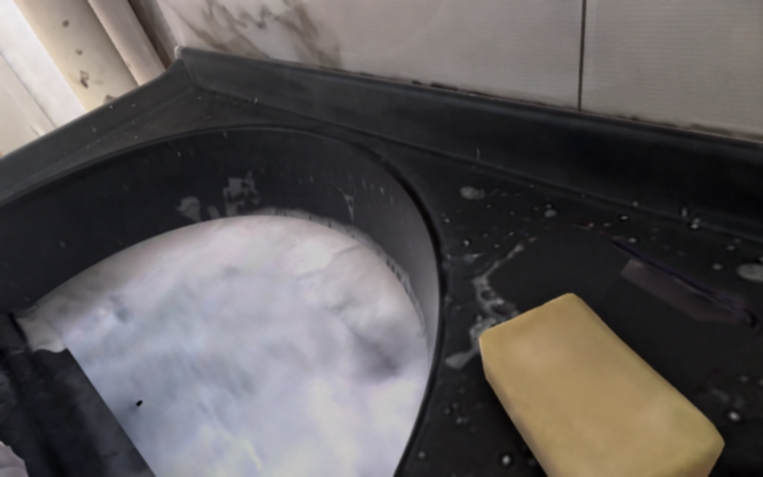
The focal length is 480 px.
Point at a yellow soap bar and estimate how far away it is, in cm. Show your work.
Location: (535, 359)
Endpoints: (539, 463), (640, 356)
Apparent size = sqrt((640 - 539)**2 + (463 - 356)**2) = 147 px
True size ~ 5.0 cm
Depth = focal length * true size / apparent size = 480 * 5.0 / 147 = 16.3 cm
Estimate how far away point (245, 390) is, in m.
0.344
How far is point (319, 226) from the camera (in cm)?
46.8
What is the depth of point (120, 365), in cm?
38.9
